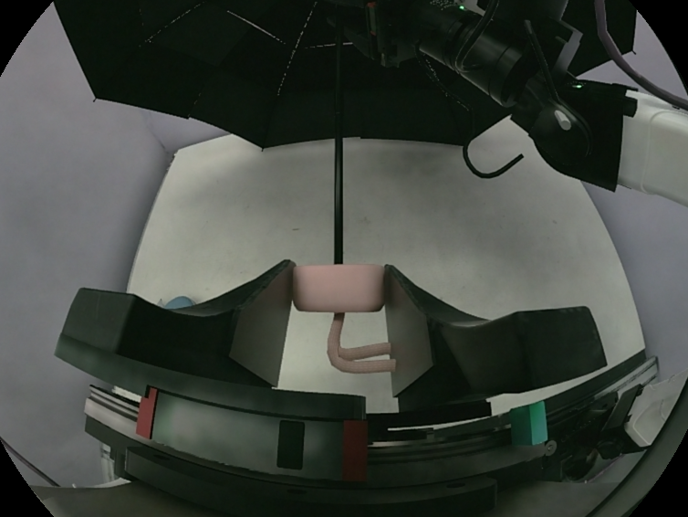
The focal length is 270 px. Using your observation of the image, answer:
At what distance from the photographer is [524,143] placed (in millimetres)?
540

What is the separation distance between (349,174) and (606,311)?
1.970 feet

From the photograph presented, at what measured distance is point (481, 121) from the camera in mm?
454

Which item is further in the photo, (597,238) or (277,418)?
(597,238)

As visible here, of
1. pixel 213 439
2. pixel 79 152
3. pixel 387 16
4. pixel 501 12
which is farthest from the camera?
pixel 79 152

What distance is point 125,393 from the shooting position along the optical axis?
345 mm

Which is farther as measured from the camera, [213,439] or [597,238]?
[597,238]

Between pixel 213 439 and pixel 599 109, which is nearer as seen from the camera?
pixel 213 439

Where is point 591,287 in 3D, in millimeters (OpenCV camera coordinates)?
(483, 56, 358)

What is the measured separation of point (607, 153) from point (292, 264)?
196 millimetres

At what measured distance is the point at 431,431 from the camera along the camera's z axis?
92 mm

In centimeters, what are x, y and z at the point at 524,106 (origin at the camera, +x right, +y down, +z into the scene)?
(11.0, -9.3, 11.8)

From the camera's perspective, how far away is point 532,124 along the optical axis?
4.79 inches

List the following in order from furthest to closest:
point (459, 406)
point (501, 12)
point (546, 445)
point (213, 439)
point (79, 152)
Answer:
point (79, 152) > point (546, 445) > point (501, 12) > point (459, 406) > point (213, 439)

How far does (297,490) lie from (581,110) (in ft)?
0.628

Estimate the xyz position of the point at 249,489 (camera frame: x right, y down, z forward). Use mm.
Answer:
(-11, 27, 21)

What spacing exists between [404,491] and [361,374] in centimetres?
35.3

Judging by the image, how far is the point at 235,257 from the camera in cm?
45.7

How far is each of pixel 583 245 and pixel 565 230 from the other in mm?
55

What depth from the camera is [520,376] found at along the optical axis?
0.031 m

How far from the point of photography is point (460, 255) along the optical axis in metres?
0.419

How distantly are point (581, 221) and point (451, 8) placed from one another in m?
0.550

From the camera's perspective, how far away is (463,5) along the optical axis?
153 mm
